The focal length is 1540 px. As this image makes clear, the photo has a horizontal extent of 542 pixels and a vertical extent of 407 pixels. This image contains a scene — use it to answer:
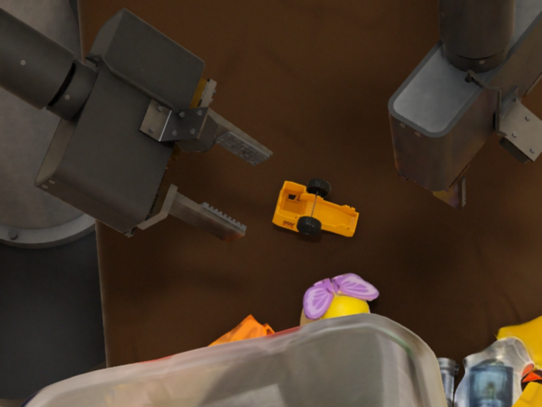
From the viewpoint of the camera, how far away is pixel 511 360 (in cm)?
117.9

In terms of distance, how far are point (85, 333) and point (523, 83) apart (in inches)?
28.54

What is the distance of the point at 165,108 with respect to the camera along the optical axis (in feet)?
3.623

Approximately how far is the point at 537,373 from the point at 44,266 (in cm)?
67.5

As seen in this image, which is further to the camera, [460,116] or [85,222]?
[85,222]

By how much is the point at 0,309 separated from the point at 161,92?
0.621 meters

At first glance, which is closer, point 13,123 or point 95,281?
point 13,123

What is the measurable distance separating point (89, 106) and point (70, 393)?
7.83 inches

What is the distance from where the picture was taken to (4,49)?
105.1 centimetres

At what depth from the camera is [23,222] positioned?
1679 millimetres

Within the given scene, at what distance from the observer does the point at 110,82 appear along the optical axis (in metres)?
1.088

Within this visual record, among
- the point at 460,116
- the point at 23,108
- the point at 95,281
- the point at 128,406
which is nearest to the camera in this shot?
the point at 460,116

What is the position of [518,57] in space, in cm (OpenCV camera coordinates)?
(16.2, -9.5, 100.9)

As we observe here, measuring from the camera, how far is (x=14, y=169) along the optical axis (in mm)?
1580

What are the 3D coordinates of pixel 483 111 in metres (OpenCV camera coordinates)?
(0.139, -0.060, 1.007)

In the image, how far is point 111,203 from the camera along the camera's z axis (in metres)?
1.069

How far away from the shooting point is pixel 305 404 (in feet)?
3.624
